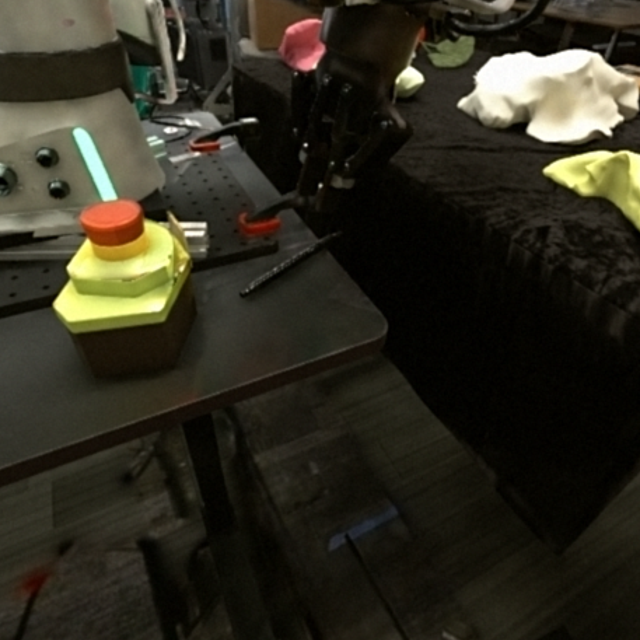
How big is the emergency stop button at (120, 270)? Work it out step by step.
True size ≈ 12.8 cm
Edge pixels: (112, 198), (132, 373)
Apparent size = √((132 − 112)² + (373 − 198)²) = 176 px
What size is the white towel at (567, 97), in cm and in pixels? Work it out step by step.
True size ≈ 25.7 cm
Edge pixels: (466, 97), (638, 97)
Apparent size = 638 − 466 = 172 px
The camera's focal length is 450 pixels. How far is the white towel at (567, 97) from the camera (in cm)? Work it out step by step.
Distance = focal length × true size ÷ apparent size = 450 × 25.7 ÷ 172 = 67.2 cm
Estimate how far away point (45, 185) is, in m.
0.397
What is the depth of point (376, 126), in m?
0.334
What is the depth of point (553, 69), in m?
0.608
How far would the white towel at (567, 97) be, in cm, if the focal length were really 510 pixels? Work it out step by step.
Distance = focal length × true size ÷ apparent size = 510 × 25.7 ÷ 172 = 76.2 cm
